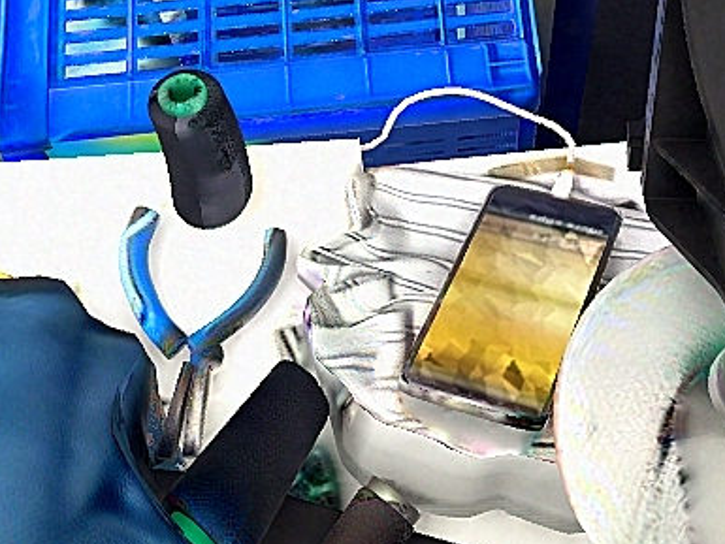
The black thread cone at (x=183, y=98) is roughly 0.04 meters across.
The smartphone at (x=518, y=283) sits 0.60 meters from the camera.
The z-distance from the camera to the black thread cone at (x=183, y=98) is 0.60 meters.
